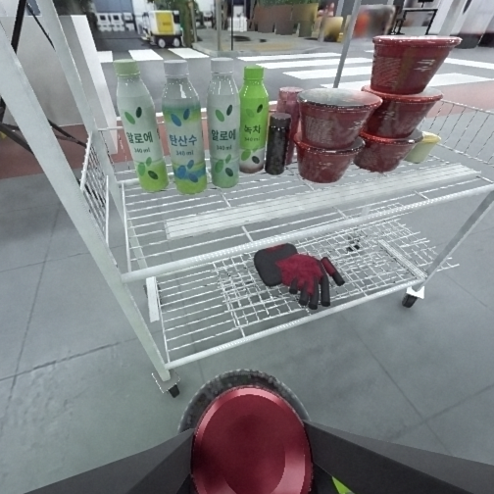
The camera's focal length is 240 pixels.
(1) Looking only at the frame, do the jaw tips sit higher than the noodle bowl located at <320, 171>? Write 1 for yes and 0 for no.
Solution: 0.
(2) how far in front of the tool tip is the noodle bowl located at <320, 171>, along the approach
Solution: Around 31.3 centimeters to go.
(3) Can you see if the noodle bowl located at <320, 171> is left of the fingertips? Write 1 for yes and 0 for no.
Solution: 0
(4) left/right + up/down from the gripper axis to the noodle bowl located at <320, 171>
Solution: Move the gripper 15.0 centimeters to the right and 25.8 centimeters up.
